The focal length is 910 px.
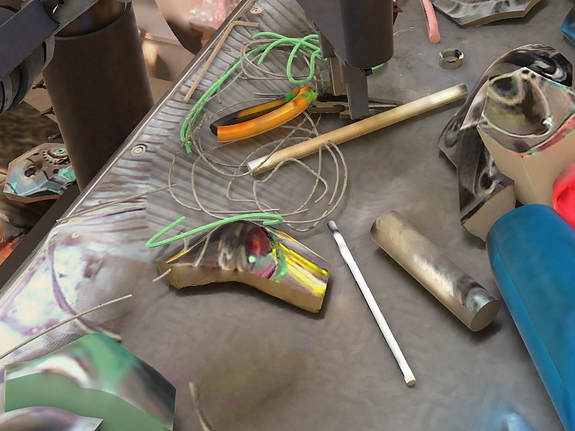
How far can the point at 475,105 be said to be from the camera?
35.99 inches

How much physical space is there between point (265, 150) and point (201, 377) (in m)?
0.289

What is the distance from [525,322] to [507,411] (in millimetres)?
76

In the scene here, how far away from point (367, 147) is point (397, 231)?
16.8 centimetres

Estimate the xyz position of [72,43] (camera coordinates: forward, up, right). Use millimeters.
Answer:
(1285, 244, -306)

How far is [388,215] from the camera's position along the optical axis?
2.712 ft

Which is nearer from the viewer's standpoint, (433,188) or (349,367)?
(349,367)

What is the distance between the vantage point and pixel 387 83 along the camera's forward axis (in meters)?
1.028

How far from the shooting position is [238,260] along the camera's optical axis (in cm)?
82.4

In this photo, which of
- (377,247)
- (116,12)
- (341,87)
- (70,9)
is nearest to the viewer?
(70,9)

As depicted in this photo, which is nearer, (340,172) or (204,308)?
(204,308)

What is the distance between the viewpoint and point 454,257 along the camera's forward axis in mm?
840

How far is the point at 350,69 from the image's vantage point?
857 millimetres

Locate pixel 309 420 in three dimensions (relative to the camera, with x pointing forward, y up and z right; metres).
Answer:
(0.734, -0.166, 0.018)

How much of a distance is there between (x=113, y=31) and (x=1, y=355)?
641 millimetres

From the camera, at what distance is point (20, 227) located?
86.58 inches

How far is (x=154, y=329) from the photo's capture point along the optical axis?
812mm
